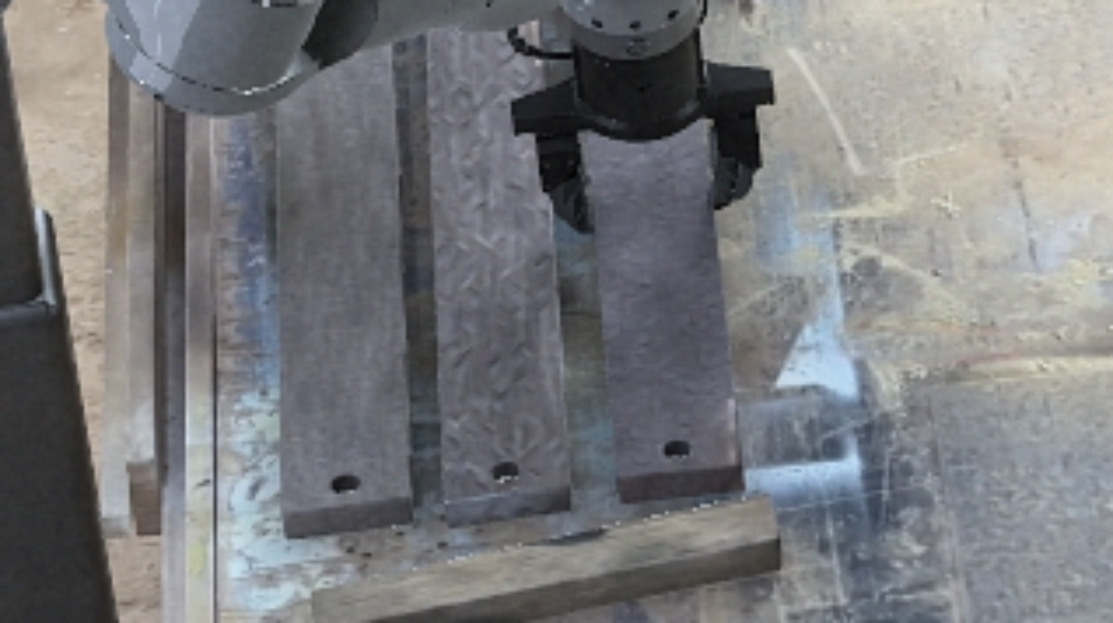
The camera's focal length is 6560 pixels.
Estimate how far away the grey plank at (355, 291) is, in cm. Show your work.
Real span ≈ 7.5 cm
Endpoints: (276, 293), (405, 291)
Span in the image = √((405 − 276)² + (293 − 291)²) = 129 px
Depth = focal length × real span / span in the image = 6560 × 7.5 / 129 = 381.4 cm
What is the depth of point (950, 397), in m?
3.66
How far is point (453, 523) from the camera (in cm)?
360.2
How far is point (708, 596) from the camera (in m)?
3.54
